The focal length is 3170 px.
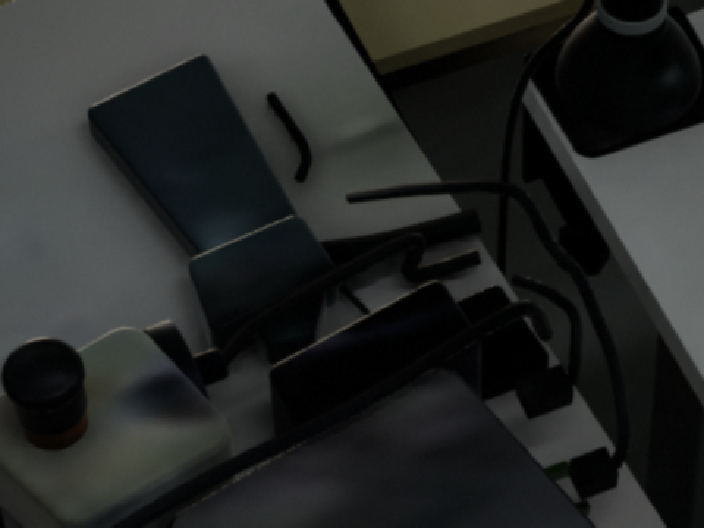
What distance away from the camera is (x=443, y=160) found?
236.9 cm

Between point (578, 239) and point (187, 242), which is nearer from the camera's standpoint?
point (187, 242)

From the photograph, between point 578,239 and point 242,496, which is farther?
point 578,239

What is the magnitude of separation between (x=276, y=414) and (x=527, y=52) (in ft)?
3.704

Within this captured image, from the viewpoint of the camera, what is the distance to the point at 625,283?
2297mm

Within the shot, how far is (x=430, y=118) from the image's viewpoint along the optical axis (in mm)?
2393

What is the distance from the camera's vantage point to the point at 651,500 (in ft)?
5.462

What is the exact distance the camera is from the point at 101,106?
4.759 feet

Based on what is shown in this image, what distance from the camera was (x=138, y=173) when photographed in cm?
142.8

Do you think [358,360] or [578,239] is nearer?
[358,360]

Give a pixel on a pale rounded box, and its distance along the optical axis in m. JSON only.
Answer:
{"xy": [125, 434], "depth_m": 1.310}

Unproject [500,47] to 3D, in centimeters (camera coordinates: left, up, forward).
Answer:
(-7.3, 10.6, 155.1)

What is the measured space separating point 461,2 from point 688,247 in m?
0.225

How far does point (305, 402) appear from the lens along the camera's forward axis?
4.291ft

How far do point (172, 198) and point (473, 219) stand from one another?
0.442ft

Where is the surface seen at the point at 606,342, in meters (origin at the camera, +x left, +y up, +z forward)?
(-0.103, -0.032, 1.277)

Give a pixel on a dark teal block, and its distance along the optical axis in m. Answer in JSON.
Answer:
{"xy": [197, 121], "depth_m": 1.444}

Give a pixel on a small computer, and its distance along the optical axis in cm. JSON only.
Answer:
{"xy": [436, 475], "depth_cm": 128.6}

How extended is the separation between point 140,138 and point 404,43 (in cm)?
15.7

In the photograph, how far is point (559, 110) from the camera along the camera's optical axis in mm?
1413
